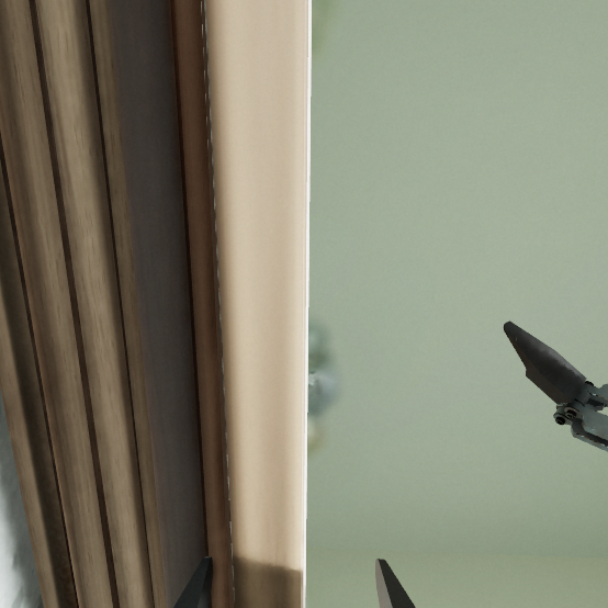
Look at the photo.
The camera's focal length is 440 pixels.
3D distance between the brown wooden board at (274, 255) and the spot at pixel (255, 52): 3 centimeters.
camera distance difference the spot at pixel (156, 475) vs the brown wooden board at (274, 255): 5 centimeters.
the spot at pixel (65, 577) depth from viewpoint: 16 centimeters.
